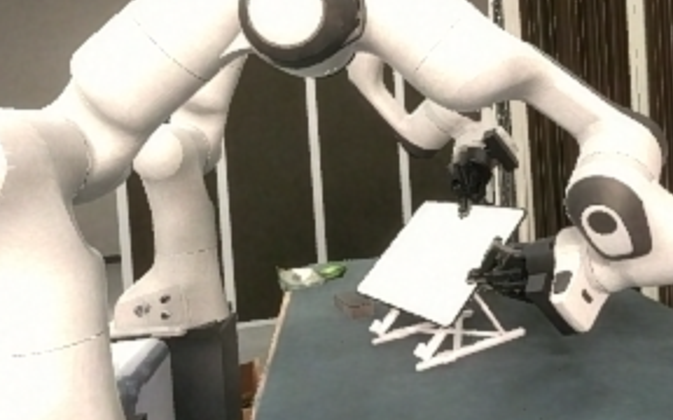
1. Find the depth of the white folding stand located at (431, 346). Give it in centimetres.
85.0
2. In terms of distance to the camera, which is greater: pixel (157, 311) or the white board located at (431, 250)?
pixel (157, 311)
3. quick q: pixel (211, 288) under 300 centimeters from the cam?
Yes.
4. Let me know the depth of pixel (503, 159). Give it in centimetres.
103.0
